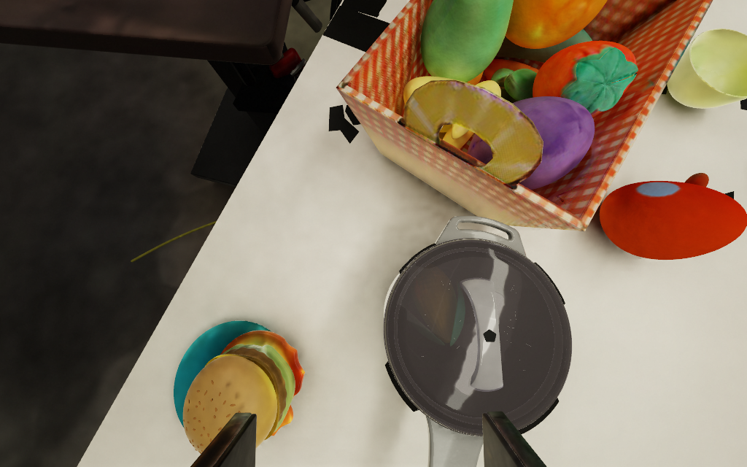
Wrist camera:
- how much further does the gripper need to advance to be level with the dark saucepan lid at <438, 314>
Report lengths in inches.
- 1.9 inches
- How far does the red rounded toy at <649, 216> lie from the point of view of this shot? Report lengths in inches.
- 7.5 inches
- How far forward until the jaws are level with pixel <197, 305>? Report lengths in inches.
- 5.6 inches
- How far must the end effector travel sideways and vertically to aim directly at the red rounded toy at <649, 216>? Report lengths in inches.
- Right: 8.6 inches; up: 3.5 inches
- how far away is pixel <592, 401> from the camera in this shot
Report lengths in inches.
- 8.5 inches
